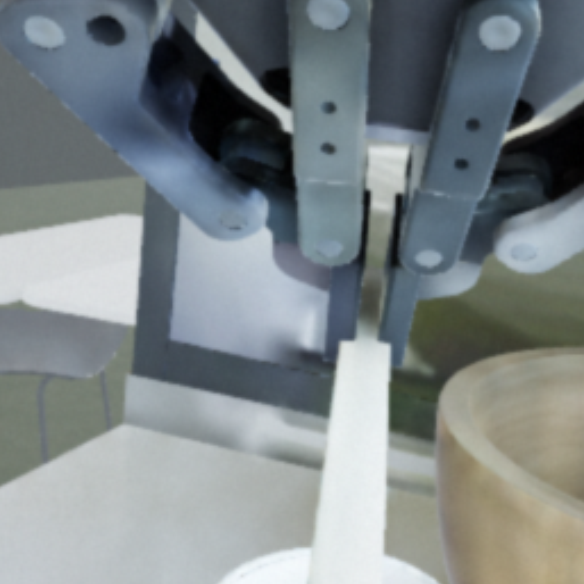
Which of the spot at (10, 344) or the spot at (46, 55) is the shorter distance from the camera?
Of the spot at (46, 55) and the spot at (10, 344), the one nearer the lens is the spot at (46, 55).

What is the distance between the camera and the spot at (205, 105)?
The spot at (205, 105) is at a depth of 18.8 cm.

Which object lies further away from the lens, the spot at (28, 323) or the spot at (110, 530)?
Measured from the camera, the farther of the spot at (28, 323) and the spot at (110, 530) is the spot at (28, 323).

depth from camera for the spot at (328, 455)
The spot at (328, 455) has a depth from the camera of 19.2 cm.

